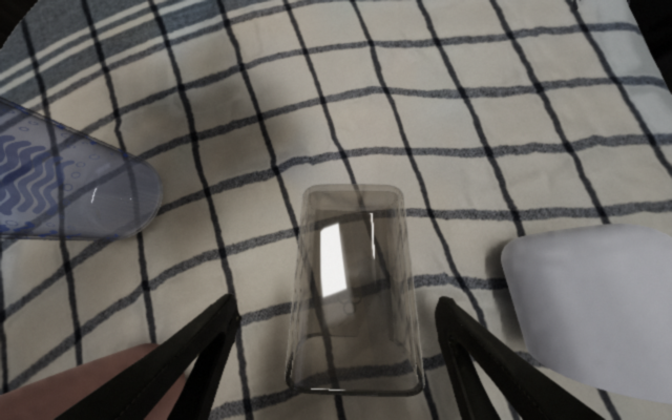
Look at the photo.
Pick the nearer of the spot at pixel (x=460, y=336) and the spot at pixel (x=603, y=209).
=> the spot at pixel (x=460, y=336)
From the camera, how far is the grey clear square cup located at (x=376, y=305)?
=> around 3.6 in
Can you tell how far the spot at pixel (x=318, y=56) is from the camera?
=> around 7.4 in
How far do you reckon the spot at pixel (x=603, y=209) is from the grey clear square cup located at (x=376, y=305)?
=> around 7.5 in
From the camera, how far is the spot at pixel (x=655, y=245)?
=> around 3.4 in
